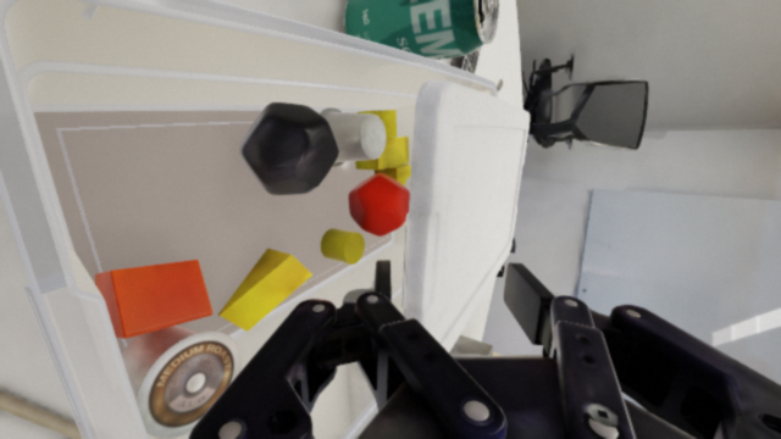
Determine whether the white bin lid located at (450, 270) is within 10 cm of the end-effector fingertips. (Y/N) Y
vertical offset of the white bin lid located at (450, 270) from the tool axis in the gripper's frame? 2.9 cm down
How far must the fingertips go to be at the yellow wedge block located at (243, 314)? 15.3 cm
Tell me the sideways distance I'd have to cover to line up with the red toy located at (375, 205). 4.1 cm to the left
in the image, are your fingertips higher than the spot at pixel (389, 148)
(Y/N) N
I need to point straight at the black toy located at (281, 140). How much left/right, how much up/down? 9.3 cm to the left; 6.5 cm up
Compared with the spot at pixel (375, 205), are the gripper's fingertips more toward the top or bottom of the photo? bottom
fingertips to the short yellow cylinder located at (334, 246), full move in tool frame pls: 7.7 cm to the left; 2.9 cm down; 11.4 cm forward
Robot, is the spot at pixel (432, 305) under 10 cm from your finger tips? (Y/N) Y
